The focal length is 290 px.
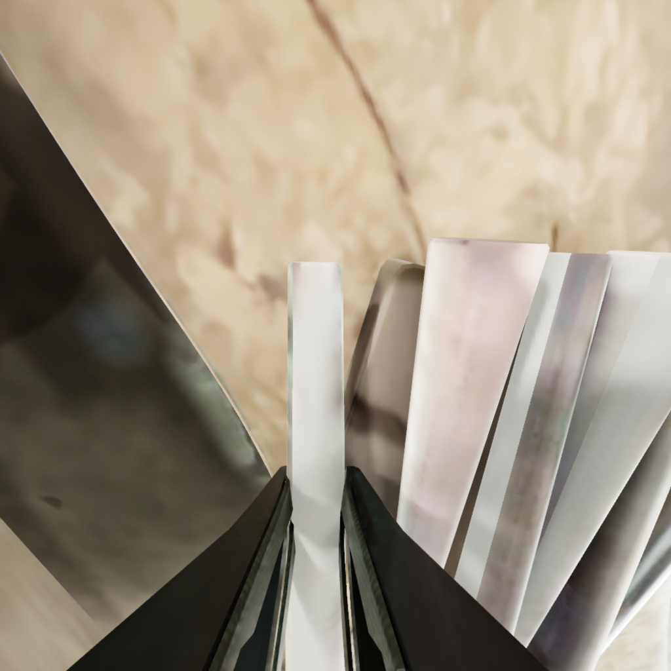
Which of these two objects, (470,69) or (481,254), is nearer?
(481,254)

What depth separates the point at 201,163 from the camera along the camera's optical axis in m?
0.081

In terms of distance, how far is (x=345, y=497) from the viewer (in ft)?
0.259

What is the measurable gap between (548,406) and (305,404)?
0.062 meters

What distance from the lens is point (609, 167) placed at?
0.089 m

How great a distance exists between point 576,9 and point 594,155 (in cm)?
3.7

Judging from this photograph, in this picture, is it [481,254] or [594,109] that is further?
[594,109]

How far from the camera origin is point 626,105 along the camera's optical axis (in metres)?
0.084

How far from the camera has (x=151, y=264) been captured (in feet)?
0.291

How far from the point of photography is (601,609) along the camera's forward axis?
0.318 ft

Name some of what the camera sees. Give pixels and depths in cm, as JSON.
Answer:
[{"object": "pale pink tapered rod", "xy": [461, 300], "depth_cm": 5.8}]

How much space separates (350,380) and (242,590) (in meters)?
0.062

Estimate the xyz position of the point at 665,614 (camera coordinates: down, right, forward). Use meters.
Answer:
(0.170, 0.201, 0.176)

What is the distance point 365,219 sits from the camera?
0.089 meters

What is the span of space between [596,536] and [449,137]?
5.24 inches

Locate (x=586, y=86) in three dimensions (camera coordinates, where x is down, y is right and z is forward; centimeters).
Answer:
(-7.0, 7.1, 8.2)

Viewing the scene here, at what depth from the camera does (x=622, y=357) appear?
0.223 feet
